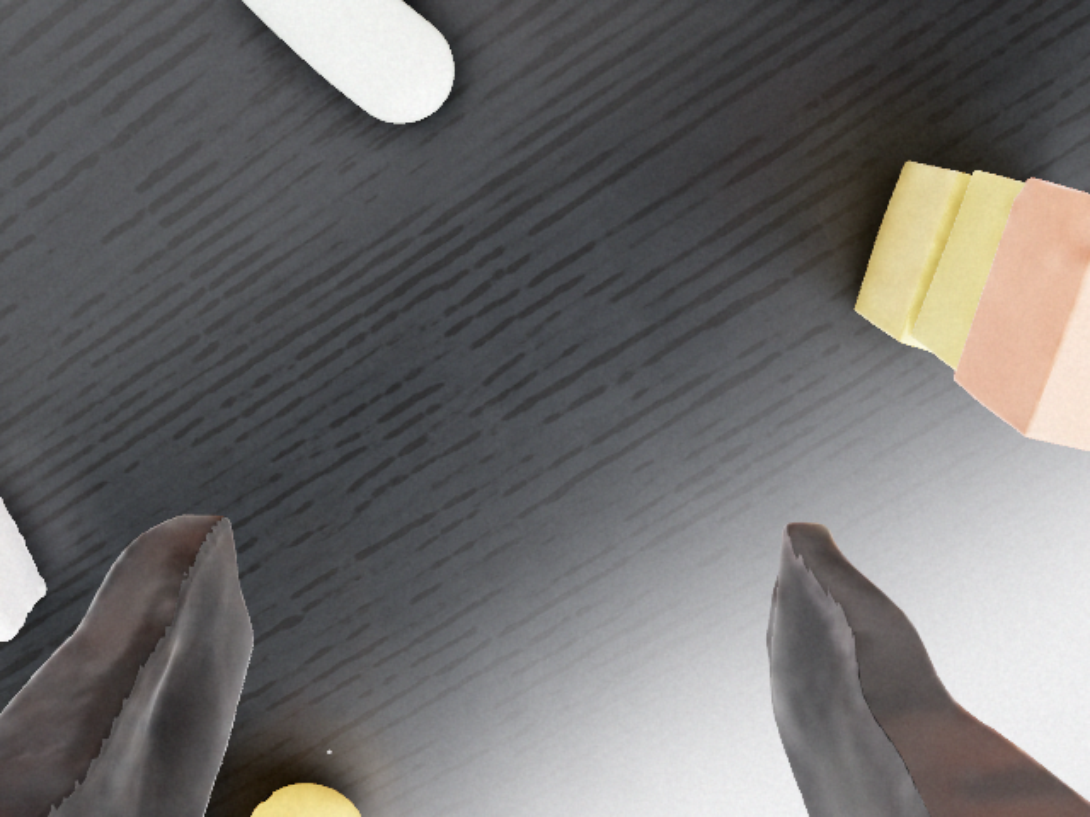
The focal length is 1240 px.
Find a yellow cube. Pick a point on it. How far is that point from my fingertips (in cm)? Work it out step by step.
Where the fingertips would meet: pixel (487, 581), depth ≈ 14.5 cm
Yellow cube: pixel (922, 228), depth ≈ 24.3 cm
Forward = object depth − fingertip depth = 24.3 − 14.5 = 9.8 cm
Right of the fingertips ≈ 8.1 cm
Down from the fingertips ≈ -5.6 cm
Straight-line distance = √(forward² + right² + down²) = √(9.8² + 8.1² + (-5.6)²) = 13.9 cm
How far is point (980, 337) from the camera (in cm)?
19.8
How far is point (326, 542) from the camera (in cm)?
28.8
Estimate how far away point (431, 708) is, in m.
0.300
